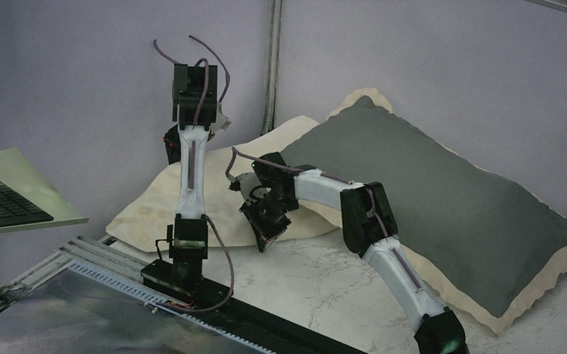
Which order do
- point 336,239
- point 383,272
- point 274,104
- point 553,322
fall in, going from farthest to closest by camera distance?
1. point 274,104
2. point 336,239
3. point 553,322
4. point 383,272

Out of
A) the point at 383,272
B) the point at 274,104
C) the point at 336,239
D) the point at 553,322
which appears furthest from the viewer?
the point at 274,104

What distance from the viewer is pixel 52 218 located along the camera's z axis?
10.258 feet

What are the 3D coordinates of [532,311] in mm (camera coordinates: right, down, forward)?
(529, 287, 3570)

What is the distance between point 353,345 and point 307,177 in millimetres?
356

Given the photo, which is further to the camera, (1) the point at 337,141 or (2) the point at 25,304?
(1) the point at 337,141

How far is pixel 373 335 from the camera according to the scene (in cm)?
345.3

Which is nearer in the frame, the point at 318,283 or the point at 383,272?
the point at 383,272

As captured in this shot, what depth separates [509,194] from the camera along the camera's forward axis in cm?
362.8

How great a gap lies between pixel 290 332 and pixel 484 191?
0.540m

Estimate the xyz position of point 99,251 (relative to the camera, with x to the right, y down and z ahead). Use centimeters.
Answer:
(-40.2, 16.2, 366.3)

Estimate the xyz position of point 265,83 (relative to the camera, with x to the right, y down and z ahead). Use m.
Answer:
(-0.045, -0.235, 4.199)

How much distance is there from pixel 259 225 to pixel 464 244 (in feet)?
1.445

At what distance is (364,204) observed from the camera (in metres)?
3.350

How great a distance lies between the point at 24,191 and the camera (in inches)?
124.49

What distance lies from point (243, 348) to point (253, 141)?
75.4 cm

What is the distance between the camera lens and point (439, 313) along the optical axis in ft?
10.576

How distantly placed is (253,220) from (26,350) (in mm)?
592

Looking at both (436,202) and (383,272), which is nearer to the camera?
(383,272)

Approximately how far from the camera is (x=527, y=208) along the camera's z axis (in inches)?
143.08

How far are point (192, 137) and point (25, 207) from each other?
46.4 cm

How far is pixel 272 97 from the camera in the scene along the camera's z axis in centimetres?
420.5

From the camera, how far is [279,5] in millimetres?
4089
